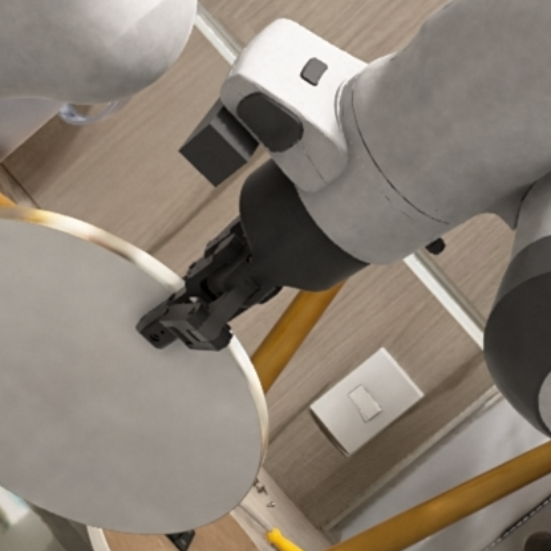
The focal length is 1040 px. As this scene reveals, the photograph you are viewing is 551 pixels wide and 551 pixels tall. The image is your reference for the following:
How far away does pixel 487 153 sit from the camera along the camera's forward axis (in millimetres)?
435

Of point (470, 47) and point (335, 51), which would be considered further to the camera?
point (335, 51)

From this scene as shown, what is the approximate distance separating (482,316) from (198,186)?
1.275 ft

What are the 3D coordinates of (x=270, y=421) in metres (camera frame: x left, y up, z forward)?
(0.007, -0.185, 1.320)

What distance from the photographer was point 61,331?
2.151ft

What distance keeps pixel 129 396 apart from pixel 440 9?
0.340 meters

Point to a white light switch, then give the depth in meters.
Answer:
(336, 408), 1.297 meters

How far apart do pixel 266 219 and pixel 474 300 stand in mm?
795

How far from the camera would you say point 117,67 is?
1.710ft

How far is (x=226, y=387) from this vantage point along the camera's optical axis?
0.638 meters

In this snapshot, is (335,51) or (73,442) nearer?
(335,51)

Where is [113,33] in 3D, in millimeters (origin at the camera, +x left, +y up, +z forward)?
(80, 119, 508)

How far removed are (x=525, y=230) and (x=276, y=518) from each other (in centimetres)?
86.2

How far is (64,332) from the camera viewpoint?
656 mm

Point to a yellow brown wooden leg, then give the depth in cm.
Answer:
[543, 460], 90.9 cm

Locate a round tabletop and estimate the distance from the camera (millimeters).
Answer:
(37, 332), 664 millimeters

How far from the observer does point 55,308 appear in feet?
2.115

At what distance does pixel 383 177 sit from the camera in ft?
1.510

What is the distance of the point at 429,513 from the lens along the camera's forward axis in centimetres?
92.7

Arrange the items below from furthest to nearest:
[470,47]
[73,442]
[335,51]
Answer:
1. [73,442]
2. [335,51]
3. [470,47]
